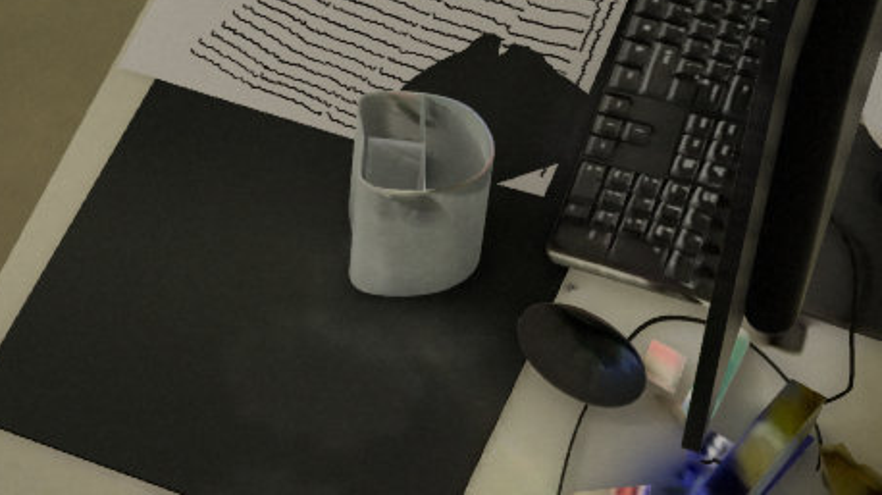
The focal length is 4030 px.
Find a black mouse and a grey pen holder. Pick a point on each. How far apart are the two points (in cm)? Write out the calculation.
Black mouse: at (588, 343), depth ≈ 249.3 cm
Grey pen holder: at (403, 230), depth ≈ 250.0 cm
Offset across the image ≈ 13.4 cm
Depth offset = 250.0 - 249.3 = 0.7 cm
Total distance = √(offset across the image² + depth offset²) = √(13.4² + 0.7²) = 13.4 cm
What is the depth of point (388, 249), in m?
2.515
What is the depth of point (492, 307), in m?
2.551
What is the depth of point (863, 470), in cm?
245.3
